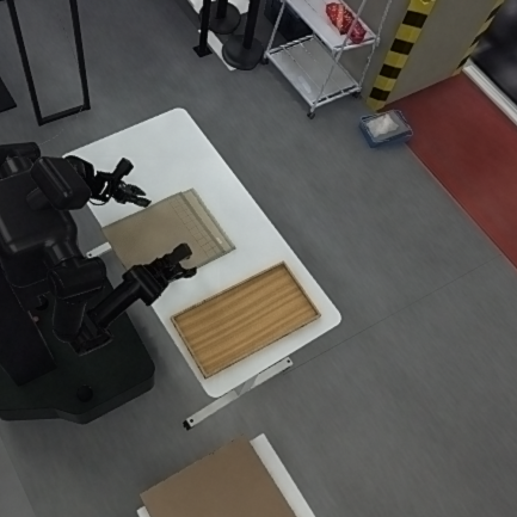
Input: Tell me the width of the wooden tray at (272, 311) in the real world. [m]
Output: 0.24 m
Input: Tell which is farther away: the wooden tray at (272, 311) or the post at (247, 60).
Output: the post
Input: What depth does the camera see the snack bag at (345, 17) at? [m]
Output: 3.31 m
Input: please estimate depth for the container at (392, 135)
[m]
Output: 3.50 m
